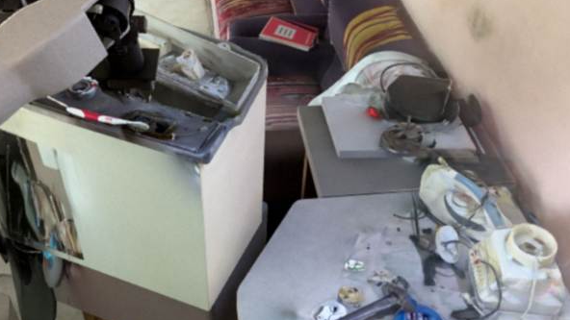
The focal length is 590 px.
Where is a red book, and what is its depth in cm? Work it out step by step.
Position in the image: (290, 34)
Edges: (264, 27), (312, 43)
Span in pixels = √((312 − 264)² + (43 − 27)²) = 51 px
Real span ≈ 24.1 cm
Distance = focal length × real span / span in pixels = 590 × 24.1 / 51 = 278.8 cm
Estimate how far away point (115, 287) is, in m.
1.597
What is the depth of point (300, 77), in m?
2.723
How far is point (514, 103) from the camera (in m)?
1.742
